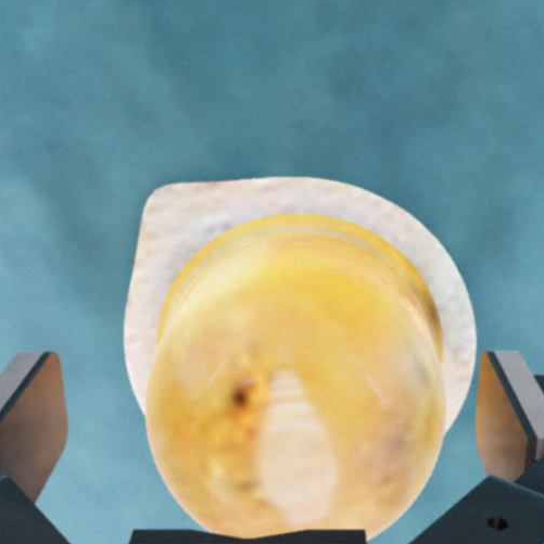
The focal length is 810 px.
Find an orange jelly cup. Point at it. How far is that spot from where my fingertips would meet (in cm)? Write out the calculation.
Where the fingertips would meet: at (272, 380), depth ≈ 17.2 cm
Orange jelly cup: at (236, 340), depth ≈ 15.1 cm
Forward = object depth − fingertip depth = 15.1 − 17.2 = -2.1 cm
Right of the fingertips ≈ -0.6 cm
Down from the fingertips ≈ -0.9 cm
Straight-line distance = √(forward² + right² + down²) = √((-2.1)² + (-0.6)² + (-0.9)²) = 2.4 cm
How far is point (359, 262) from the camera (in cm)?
17.8
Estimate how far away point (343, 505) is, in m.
0.156
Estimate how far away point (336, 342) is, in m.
0.150
